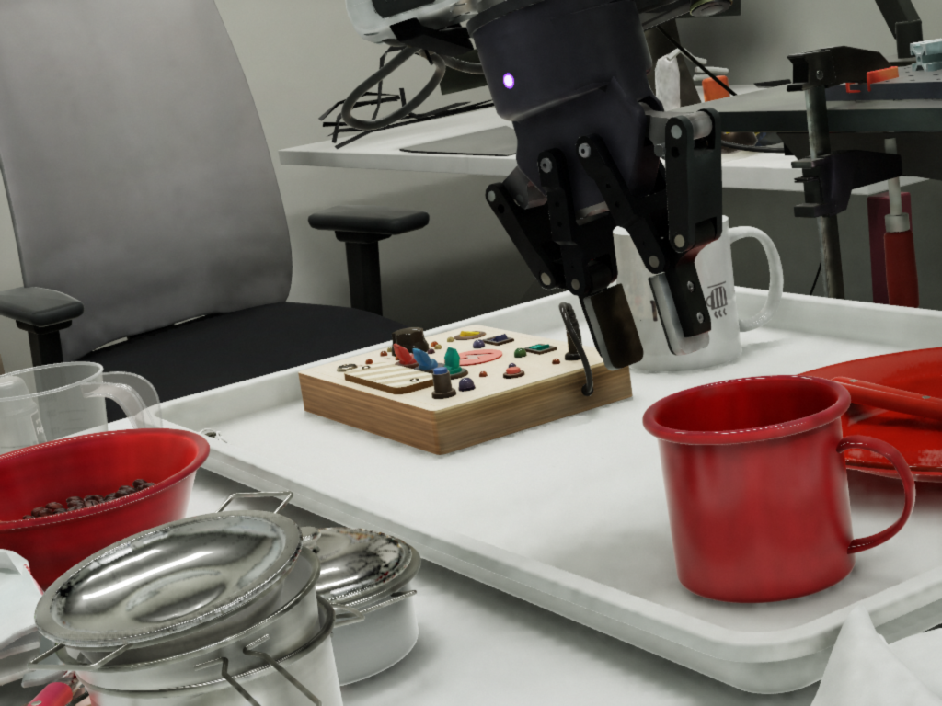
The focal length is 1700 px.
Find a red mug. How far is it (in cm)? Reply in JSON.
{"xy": [766, 530], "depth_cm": 72.3}
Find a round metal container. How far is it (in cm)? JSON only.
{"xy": [171, 670], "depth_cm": 57.7}
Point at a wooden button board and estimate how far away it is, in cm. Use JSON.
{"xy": [377, 391], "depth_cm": 109.8}
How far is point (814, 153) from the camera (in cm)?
128.7
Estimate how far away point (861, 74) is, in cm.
130.4
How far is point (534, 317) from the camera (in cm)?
132.3
